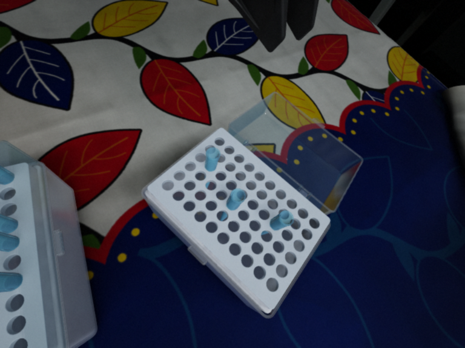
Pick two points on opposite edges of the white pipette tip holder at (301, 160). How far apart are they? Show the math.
Actual span ≈ 11.5 cm
Edges: (204, 138), (319, 245)
Span in pixels = √((319 − 204)² + (245 − 138)²) = 157 px
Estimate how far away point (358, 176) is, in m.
0.261
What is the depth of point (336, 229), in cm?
22.8
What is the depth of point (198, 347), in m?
0.167
